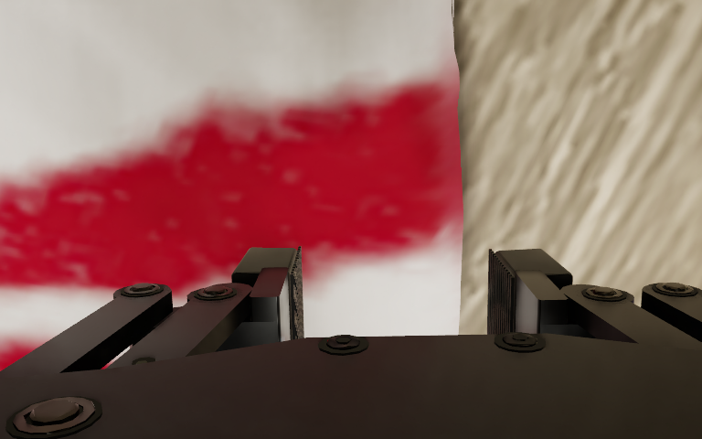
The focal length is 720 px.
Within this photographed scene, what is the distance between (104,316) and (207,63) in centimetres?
7.4

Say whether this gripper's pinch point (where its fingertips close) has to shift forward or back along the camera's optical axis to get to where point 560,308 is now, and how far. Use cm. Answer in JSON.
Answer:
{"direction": "back", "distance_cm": 3.3}

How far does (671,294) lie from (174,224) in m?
0.100

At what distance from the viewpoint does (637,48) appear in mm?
155

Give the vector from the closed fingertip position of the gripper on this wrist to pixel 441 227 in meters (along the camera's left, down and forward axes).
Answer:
(-0.012, -0.011, 0.032)

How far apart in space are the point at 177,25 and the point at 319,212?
48 millimetres

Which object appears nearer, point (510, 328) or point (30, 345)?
point (510, 328)

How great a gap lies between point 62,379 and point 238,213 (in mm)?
94

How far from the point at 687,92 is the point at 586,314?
91mm

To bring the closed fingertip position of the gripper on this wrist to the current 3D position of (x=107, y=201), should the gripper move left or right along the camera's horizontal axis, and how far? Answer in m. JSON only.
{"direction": "left", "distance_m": 0.059}

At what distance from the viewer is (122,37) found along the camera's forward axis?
5.67 inches

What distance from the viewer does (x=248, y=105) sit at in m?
0.148

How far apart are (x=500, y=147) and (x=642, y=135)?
0.031 metres

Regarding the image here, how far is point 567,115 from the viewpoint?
0.158 meters

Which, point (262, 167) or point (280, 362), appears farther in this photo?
point (262, 167)

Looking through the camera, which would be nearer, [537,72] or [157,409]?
[157,409]

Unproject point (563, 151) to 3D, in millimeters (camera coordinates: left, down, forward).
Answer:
(-47, -15, 160)

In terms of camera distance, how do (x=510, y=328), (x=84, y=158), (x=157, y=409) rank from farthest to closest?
(x=84, y=158)
(x=510, y=328)
(x=157, y=409)

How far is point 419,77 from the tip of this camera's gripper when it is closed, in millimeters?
49

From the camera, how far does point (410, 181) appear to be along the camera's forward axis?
153 mm

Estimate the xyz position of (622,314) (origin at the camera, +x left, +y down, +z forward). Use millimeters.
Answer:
(-33, 11, 86)

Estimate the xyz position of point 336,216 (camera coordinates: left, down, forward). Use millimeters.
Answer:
(3, -1, 154)

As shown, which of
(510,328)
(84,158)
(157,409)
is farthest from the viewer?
(84,158)

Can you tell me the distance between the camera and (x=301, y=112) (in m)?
0.148

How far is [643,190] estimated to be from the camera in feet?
0.533

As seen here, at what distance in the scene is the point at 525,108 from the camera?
0.157m

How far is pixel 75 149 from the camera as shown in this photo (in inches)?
5.89
